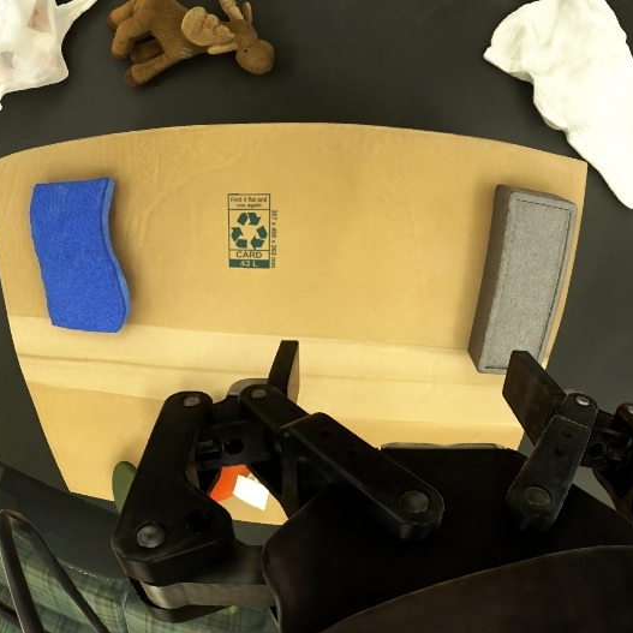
1. How far ahead of the fingertips, in the direction they point, is the grey block? Use metres. Use a full sentence.
Along the gripper's pointing direction, the grey block lies ahead of the fingertips by 0.086 m.
2. if the hand moves 0.22 m straight ahead, does it still fall short of point [454, 233]
Reply YES or NO.
NO
3. The blue sponge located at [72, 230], left or right of the fingertips, and how much? Use metres. Use a full sentence.
The lateral offset of the blue sponge from the gripper fingertips is 0.214 m to the left.
